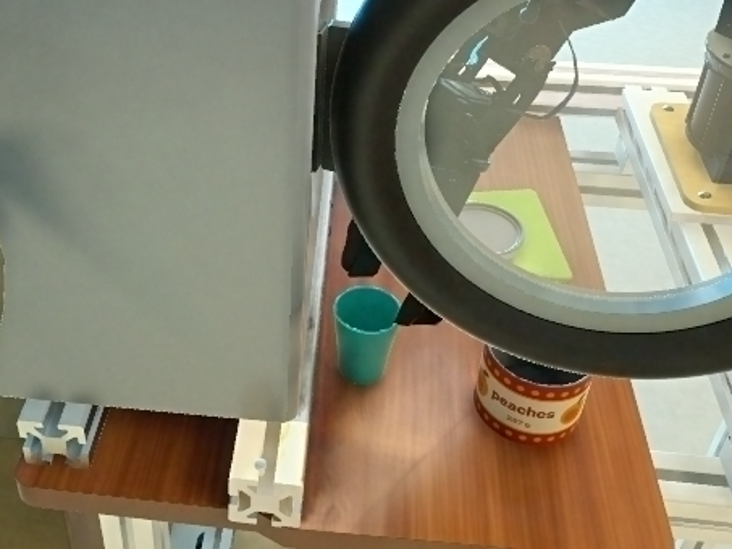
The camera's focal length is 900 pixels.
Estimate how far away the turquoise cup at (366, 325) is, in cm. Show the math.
Actual size ≈ 6.2 cm
Endpoints: (366, 286), (366, 383)
Size in the image = 383 - 286 = 97 px
Distance from the camera = focal length · actual size / size in the image = 900 · 6.2 / 97 = 57.5 cm
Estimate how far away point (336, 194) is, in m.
0.74
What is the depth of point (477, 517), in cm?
49.6
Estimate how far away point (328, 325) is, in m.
0.61
